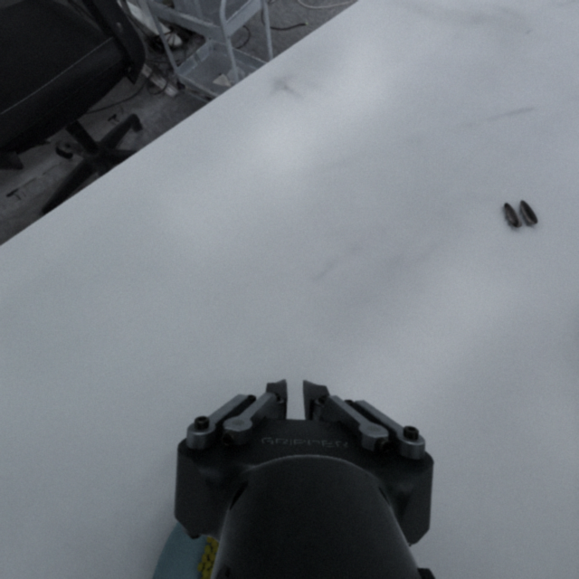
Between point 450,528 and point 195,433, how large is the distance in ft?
0.745

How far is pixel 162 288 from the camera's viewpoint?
11.79 inches

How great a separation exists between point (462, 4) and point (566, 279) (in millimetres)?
419

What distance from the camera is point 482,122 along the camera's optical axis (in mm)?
346

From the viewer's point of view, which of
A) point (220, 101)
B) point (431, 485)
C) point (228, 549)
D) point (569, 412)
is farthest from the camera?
point (220, 101)

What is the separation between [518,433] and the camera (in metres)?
0.237

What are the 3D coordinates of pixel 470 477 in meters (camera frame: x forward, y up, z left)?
(0.229, -0.144, -0.139)

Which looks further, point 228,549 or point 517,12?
point 517,12

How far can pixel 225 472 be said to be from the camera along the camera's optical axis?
95 mm

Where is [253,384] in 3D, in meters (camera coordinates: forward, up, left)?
(0.262, -0.084, 0.031)

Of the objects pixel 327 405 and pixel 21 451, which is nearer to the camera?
pixel 327 405

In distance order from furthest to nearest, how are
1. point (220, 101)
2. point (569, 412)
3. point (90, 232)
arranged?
point (220, 101), point (90, 232), point (569, 412)

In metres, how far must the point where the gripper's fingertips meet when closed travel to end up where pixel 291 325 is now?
0.064

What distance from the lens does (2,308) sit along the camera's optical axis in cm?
30.3

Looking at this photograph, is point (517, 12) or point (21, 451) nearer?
point (21, 451)

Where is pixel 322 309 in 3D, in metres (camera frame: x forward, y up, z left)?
(0.281, -0.019, -0.031)

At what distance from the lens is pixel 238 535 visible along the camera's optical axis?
65mm

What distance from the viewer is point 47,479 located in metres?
0.247

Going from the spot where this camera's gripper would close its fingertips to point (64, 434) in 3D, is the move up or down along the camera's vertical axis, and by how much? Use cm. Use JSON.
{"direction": "down", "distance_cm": 5.6}

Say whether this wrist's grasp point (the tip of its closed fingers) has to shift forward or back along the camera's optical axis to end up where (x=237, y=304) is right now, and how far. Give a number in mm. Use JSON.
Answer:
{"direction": "forward", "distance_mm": 64}

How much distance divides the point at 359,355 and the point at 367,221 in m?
0.139

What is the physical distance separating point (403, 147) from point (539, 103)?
6.85 inches

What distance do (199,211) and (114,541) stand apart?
29.9 cm

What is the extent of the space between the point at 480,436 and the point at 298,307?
18.1 cm

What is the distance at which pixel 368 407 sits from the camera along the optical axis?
0.136 metres

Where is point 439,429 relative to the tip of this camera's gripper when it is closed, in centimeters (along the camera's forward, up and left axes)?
(1.6, -4.4, -11.7)

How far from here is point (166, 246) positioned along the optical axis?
0.316 metres
